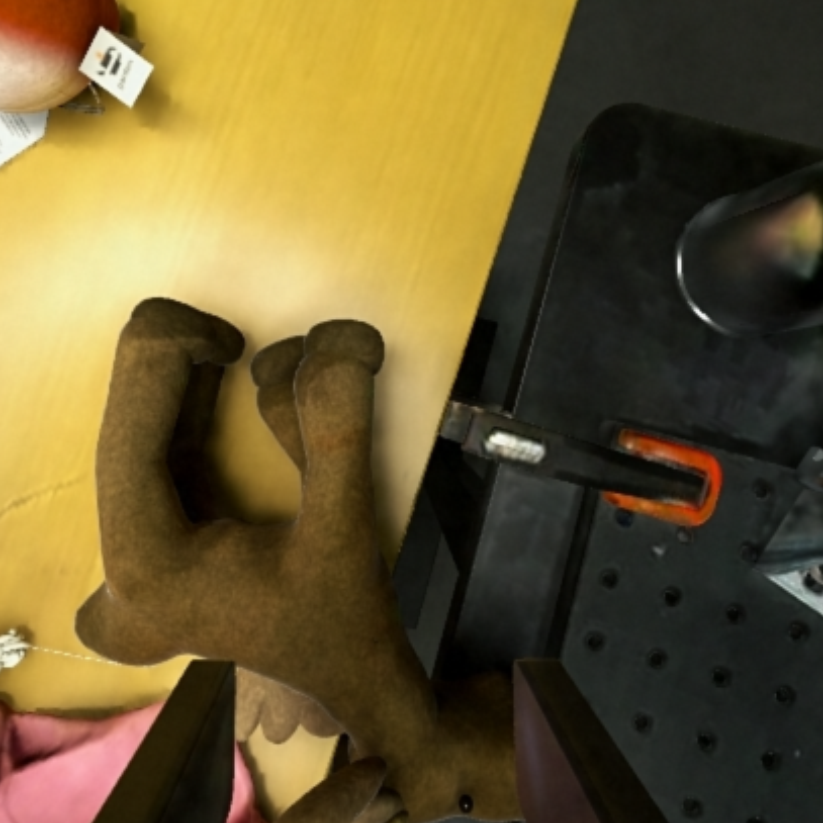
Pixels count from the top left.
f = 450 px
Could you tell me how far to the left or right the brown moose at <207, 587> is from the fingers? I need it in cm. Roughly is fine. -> Probably 5cm left.
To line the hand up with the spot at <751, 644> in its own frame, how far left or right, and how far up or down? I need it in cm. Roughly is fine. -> Shift 15cm right and 5cm down.
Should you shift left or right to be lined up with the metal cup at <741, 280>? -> Right, as far as I can tell.
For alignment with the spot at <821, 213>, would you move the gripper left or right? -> For the spot at <821, 213>, it's right.
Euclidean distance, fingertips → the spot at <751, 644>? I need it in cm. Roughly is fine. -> Roughly 20cm.
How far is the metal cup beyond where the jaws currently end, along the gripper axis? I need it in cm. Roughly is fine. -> Looks like 9cm.
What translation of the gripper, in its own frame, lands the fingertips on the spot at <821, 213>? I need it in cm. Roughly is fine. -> Shift 14cm right, 10cm up and 6cm forward.
